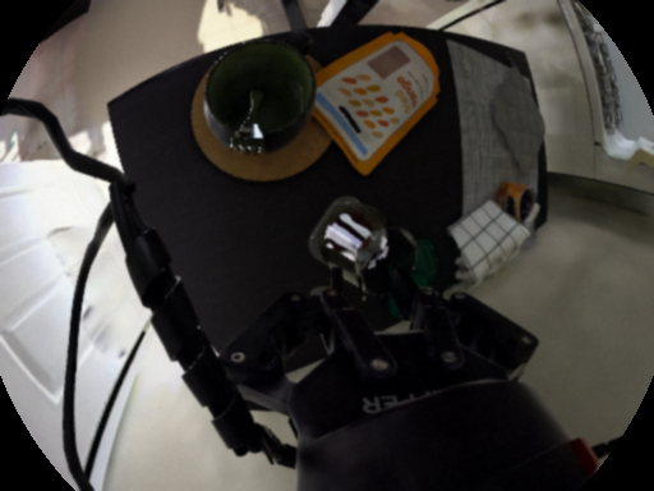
the gray woven placemat @ 474,79 vs the orange snack pouch @ 403,91, which is further away

The gray woven placemat.

Give me the depth of the orange can @ 512,192.

37 centimetres.

Distance between the surface at 385,60 and the orange can @ 512,192 please

35 centimetres.

Taking depth into account, what's the distance between the gray quilted pot holder @ 520,140 and the white checked towel @ 482,252?

30 centimetres.

